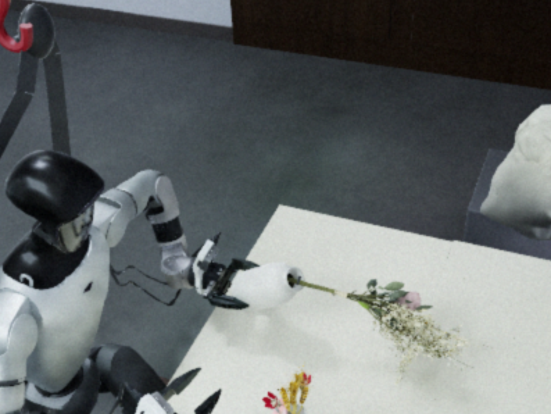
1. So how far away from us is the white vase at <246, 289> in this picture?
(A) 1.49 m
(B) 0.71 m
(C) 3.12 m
(A) 1.49 m
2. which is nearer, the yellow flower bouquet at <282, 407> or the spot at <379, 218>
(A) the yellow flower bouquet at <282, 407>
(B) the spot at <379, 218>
(A) the yellow flower bouquet at <282, 407>
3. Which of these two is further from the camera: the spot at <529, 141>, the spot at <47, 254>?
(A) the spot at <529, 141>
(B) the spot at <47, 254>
(A) the spot at <529, 141>
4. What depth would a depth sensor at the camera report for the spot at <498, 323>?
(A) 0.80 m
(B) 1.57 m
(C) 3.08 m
(B) 1.57 m
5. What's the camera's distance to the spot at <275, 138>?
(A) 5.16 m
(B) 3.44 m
(B) 3.44 m
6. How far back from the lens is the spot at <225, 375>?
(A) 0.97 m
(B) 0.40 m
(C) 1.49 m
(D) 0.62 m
(C) 1.49 m
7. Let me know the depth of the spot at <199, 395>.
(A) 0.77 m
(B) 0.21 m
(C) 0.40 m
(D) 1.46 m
(D) 1.46 m
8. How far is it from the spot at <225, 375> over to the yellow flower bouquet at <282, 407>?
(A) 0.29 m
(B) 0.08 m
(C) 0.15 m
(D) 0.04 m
(A) 0.29 m
